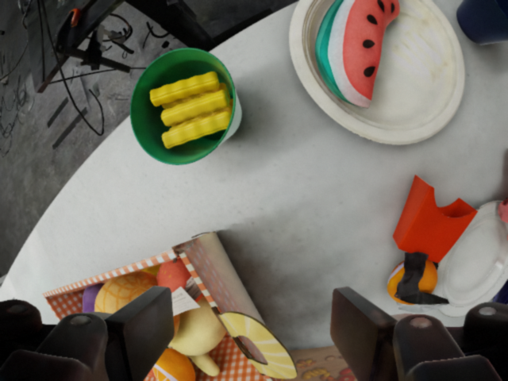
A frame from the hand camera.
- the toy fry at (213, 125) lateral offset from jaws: 2.8 centimeters left
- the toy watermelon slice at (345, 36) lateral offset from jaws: 7.0 centimeters right
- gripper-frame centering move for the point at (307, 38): 4.8 centimeters right, 18.8 centimeters up
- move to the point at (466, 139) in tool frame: 22.5 centimeters right, 11.0 centimeters up, 8.2 centimeters forward
